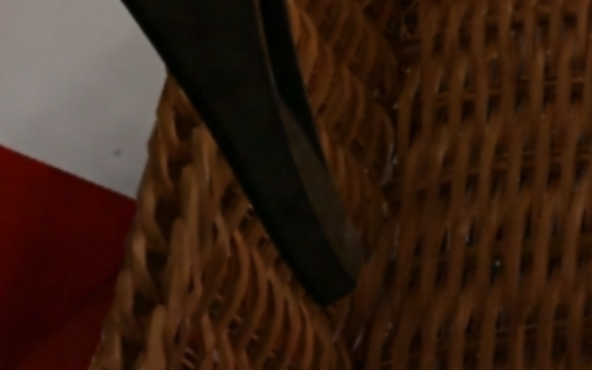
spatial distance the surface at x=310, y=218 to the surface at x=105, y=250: 0.086 metres.
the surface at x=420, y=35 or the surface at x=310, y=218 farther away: The surface at x=420, y=35.
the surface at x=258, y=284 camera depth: 0.510 metres.
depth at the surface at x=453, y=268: 0.552 metres.
